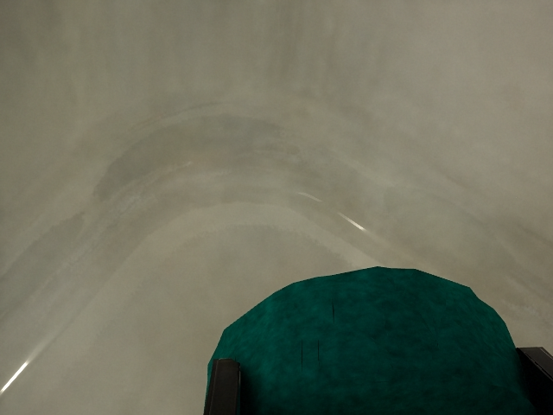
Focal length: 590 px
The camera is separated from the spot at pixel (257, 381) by 14.3 centimetres.
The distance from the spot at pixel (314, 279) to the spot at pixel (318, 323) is 1.7 centimetres.
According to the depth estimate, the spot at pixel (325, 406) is 13.3 centimetres from the camera.
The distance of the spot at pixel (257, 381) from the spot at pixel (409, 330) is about 3.9 centimetres.
